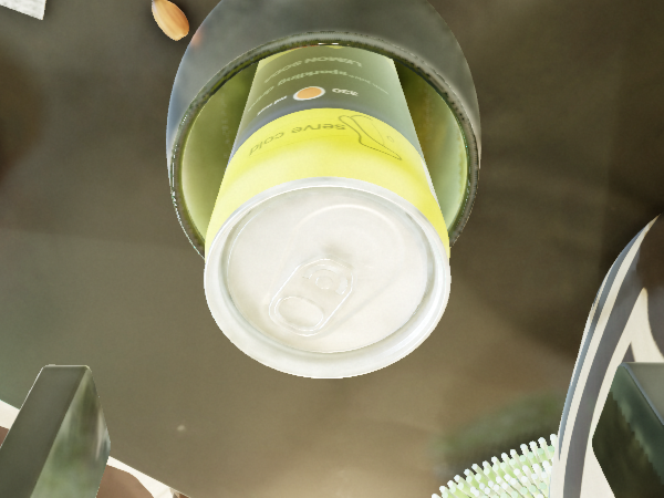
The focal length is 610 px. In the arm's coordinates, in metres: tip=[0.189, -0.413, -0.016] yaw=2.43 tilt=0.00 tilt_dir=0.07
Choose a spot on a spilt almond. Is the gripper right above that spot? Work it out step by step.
Spilt almond: pixel (163, 16)
Going straight down, the gripper lands at: (345, 276)
Gap right in the picture ≈ -0.068 m
Gap up in the picture ≈ 0.024 m
Picture right, in the arm's axes = (cos(yaw), sin(yaw)) = (cos(2.43), sin(2.43)) = (-0.757, 0.653)
Picture up, in the arm's axes = (-sin(yaw), cos(yaw)) = (-0.653, -0.757)
Move = gap right × picture right + gap up × picture up = -0.068 × (-0.757, 0.653) + 0.024 × (-0.653, -0.757) = (0.036, -0.063) m
Goal = tip + move = (0.189, -0.413) + (0.036, -0.063) = (0.225, -0.476) m
Length of the move = √(0.036² + (-0.063)²) = 0.073 m
Lined up (within 0.02 m)? 0.073 ≥ 0.02, so no
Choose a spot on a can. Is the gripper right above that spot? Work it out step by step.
Can: pixel (355, 297)
Going straight down, the gripper lands at: (345, 276)
Gap right in the picture ≈ 0.002 m
Gap up in the picture ≈ -0.006 m
Picture right, in the arm's axes = (cos(yaw), sin(yaw)) = (cos(2.43), sin(2.43)) = (-0.757, 0.653)
Picture up, in the arm's axes = (-sin(yaw), cos(yaw)) = (-0.653, -0.757)
Move = gap right × picture right + gap up × picture up = 0.002 × (-0.757, 0.653) + (-0.006) × (-0.653, -0.757) = (0.002, 0.006) m
Goal = tip + move = (0.189, -0.413) + (0.002, 0.006) = (0.191, -0.407) m
Length of the move = √(0.002² + 0.006²) = 0.006 m
Lined up (within 0.02 m)? 0.006 < 0.02, so yes
